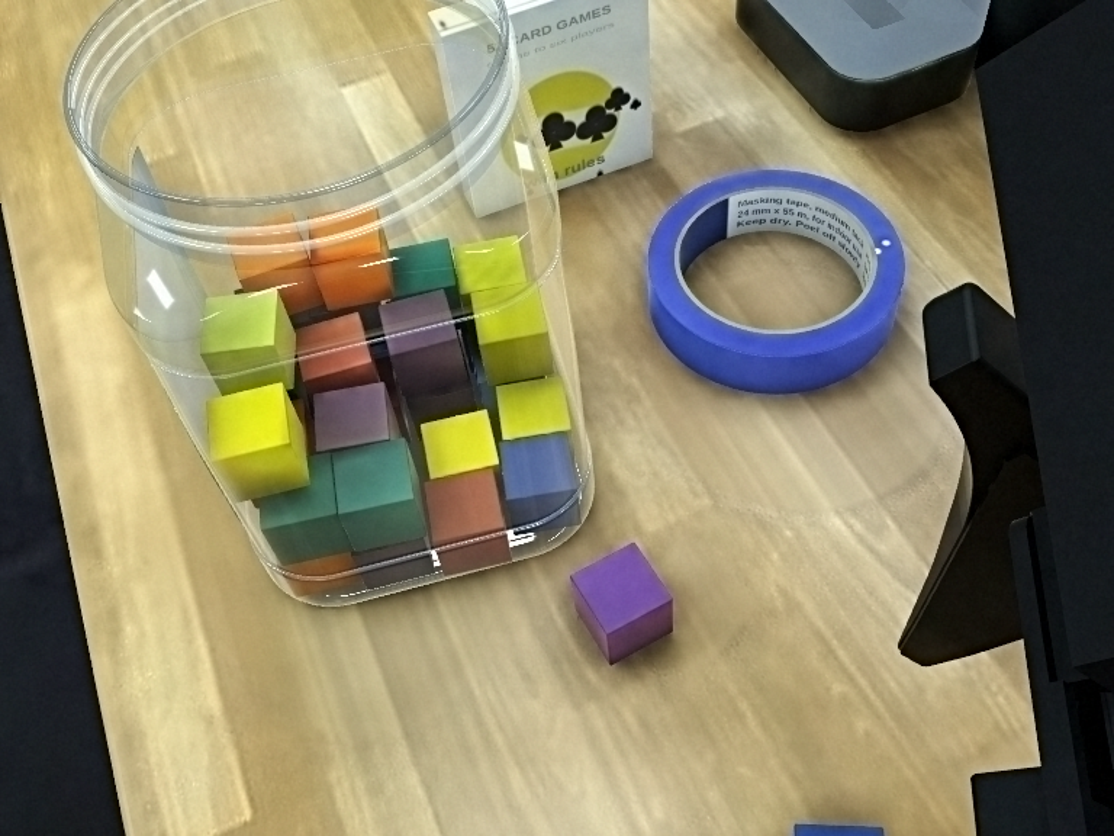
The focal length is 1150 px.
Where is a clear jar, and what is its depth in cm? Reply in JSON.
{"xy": [208, 158], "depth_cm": 39.2}
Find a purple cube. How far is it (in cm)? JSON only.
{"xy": [605, 589], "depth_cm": 38.0}
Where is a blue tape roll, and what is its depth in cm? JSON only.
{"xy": [666, 264], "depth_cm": 46.4}
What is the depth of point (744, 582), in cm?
40.6
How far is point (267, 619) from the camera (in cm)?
41.4
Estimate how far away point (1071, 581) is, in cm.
11.7
